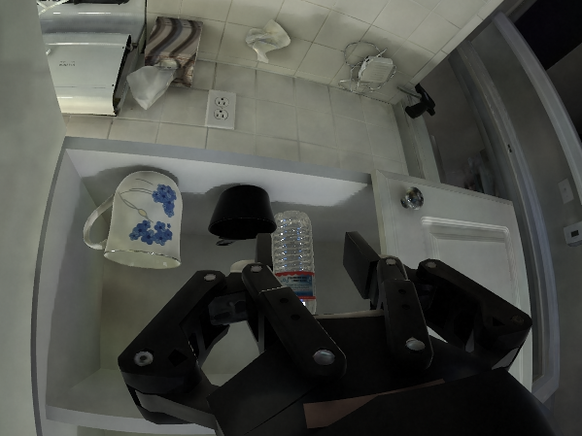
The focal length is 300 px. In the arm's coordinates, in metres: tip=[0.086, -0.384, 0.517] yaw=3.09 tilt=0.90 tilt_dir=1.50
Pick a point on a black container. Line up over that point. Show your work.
Black container: pixel (240, 204)
Where the gripper would land: above the picture
Gap right in the picture ≈ -0.049 m
Gap up in the picture ≈ -0.164 m
Picture right, in the arm's axes = (cos(yaw), sin(yaw)) = (cos(3.09), sin(3.09)) = (-0.999, 0.052)
Picture up, in the arm's axes = (-sin(yaw), cos(yaw)) = (-0.052, -0.999)
Move = gap right × picture right + gap up × picture up = -0.049 × (-0.999, 0.052) + (-0.164) × (-0.052, -0.999) = (0.057, 0.161) m
Target = tip + move = (0.086, -0.384) + (0.057, 0.161) = (0.143, -0.223) m
Length of the move = √(0.057² + 0.161²) = 0.171 m
Lined up to begin with (within 0.02 m)? 0.171 ≥ 0.02, so no
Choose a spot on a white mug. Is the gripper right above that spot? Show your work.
White mug: pixel (136, 224)
Where the gripper would land: above the picture
Gap right in the picture ≈ -0.151 m
Gap up in the picture ≈ -0.112 m
Picture right, in the arm's axes = (cos(yaw), sin(yaw)) = (cos(3.09), sin(3.09)) = (-0.999, 0.052)
Picture up, in the arm's axes = (-sin(yaw), cos(yaw)) = (-0.052, -0.999)
Move = gap right × picture right + gap up × picture up = -0.151 × (-0.999, 0.052) + (-0.112) × (-0.052, -0.999) = (0.157, 0.104) m
Target = tip + move = (0.086, -0.384) + (0.157, 0.104) = (0.243, -0.280) m
Length of the move = √(0.157² + 0.104²) = 0.188 m
Lined up (within 0.02 m)? 0.188 ≥ 0.02, so no
